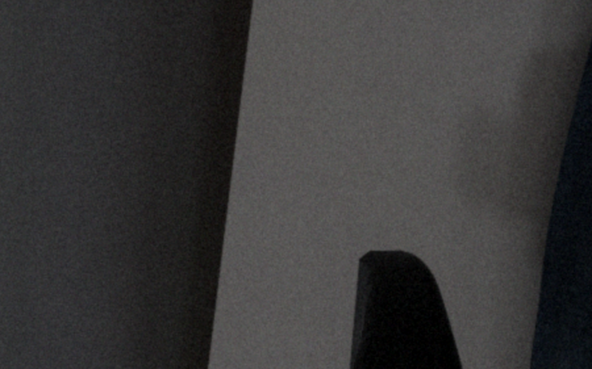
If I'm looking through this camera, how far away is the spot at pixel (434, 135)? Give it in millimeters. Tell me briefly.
Somewhere near 229 mm.
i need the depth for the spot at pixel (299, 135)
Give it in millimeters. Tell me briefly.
Approximately 246 mm.
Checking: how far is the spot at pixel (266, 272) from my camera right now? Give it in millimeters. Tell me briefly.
The depth is 263 mm.
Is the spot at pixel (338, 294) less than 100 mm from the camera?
no
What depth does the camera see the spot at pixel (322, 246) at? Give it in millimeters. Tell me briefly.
Roughly 252 mm from the viewpoint.
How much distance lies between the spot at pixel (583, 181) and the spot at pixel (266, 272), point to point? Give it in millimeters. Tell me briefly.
Best guess: 95 mm.
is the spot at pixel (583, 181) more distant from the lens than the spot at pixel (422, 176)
no
